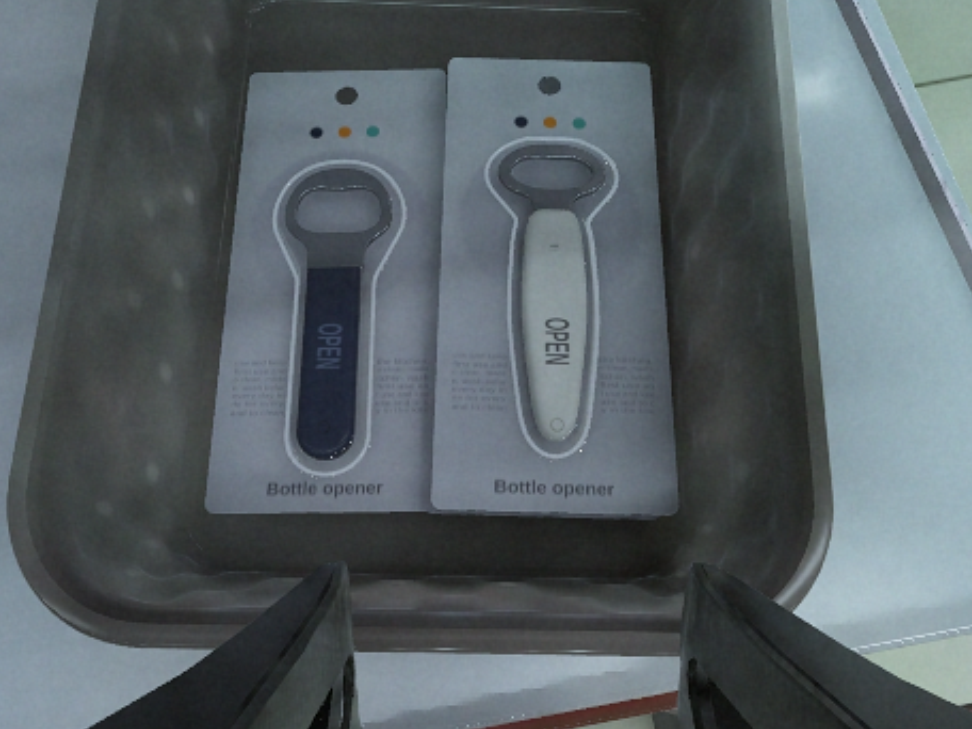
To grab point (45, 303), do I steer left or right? left
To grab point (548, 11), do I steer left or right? right
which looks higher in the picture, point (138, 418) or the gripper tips point (138, 418)
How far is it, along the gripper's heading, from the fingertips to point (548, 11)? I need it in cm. 24.8
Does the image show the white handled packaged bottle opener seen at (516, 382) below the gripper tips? no
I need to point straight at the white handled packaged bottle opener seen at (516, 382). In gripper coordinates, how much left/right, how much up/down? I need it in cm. right 0.9, down 2.8
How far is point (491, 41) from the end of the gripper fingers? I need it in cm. 24.8
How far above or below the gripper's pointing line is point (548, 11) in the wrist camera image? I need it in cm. up 7.6
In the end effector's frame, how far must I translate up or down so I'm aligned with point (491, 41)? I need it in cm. up 6.6
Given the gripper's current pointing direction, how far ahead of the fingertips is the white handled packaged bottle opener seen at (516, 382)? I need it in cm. 13.4
